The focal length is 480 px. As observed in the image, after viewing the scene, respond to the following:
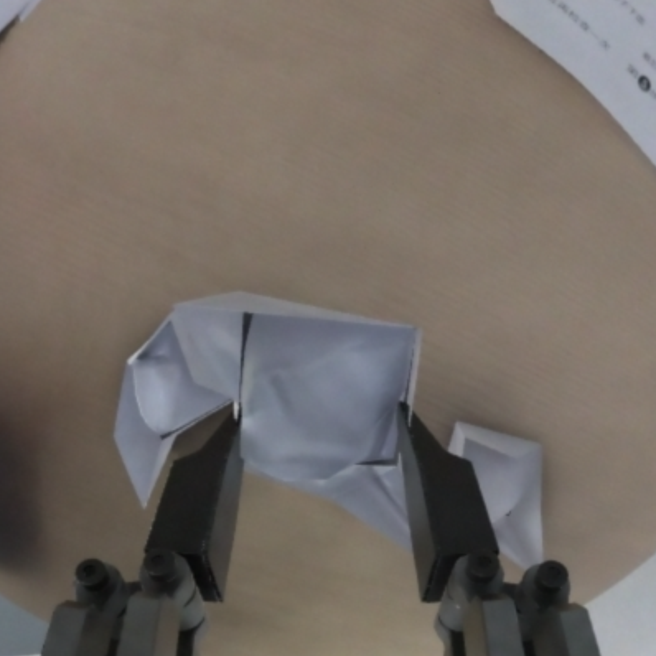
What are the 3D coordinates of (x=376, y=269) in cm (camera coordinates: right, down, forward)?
(2.2, -2.6, 21.2)

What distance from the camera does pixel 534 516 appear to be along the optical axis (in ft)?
0.724

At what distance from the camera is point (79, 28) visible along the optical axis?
0.180 m

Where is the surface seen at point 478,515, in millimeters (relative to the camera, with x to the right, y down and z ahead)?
(31, 39, 92)

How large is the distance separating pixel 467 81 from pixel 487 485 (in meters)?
0.188

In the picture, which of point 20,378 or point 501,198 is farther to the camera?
point 20,378

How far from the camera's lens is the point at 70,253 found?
0.210 meters

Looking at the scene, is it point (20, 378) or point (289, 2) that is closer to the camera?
point (289, 2)

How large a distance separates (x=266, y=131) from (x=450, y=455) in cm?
15.5

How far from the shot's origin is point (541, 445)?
0.230 m

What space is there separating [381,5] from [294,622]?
1.145 ft

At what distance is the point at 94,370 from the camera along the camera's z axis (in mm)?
226

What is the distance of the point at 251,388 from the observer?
0.127 meters

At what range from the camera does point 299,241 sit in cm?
20.9

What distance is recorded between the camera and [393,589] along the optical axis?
263 mm

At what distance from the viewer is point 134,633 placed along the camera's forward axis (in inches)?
2.36

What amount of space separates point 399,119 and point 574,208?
0.093 metres

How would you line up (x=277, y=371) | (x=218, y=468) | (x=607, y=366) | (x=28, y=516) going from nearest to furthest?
1. (x=218, y=468)
2. (x=277, y=371)
3. (x=607, y=366)
4. (x=28, y=516)

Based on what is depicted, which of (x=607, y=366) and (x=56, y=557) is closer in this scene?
(x=607, y=366)

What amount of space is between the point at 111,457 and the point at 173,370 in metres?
0.086

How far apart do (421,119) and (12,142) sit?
0.660 ft

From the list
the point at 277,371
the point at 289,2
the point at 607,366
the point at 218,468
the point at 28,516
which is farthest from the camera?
the point at 28,516

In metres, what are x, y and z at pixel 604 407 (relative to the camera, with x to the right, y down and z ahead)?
(0.150, 0.045, 0.231)
